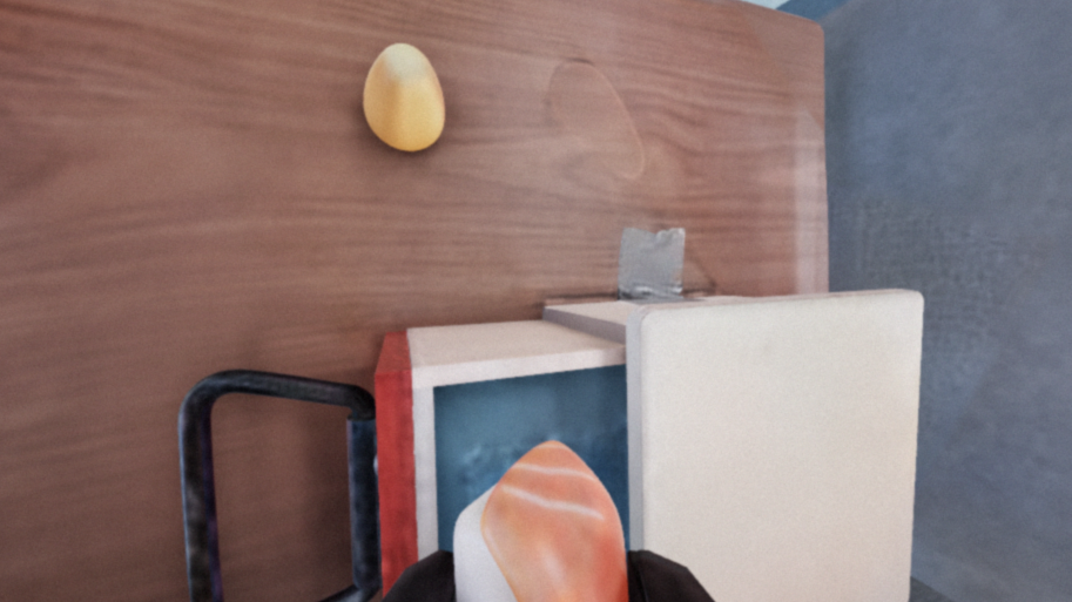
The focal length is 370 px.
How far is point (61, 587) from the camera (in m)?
0.136
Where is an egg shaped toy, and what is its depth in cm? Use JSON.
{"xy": [410, 93], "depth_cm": 13.6}
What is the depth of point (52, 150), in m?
0.130
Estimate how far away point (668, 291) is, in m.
0.230
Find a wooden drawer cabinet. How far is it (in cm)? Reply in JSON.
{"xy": [830, 431], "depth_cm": 13.9}
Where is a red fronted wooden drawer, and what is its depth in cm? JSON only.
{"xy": [384, 435], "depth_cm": 9.5}
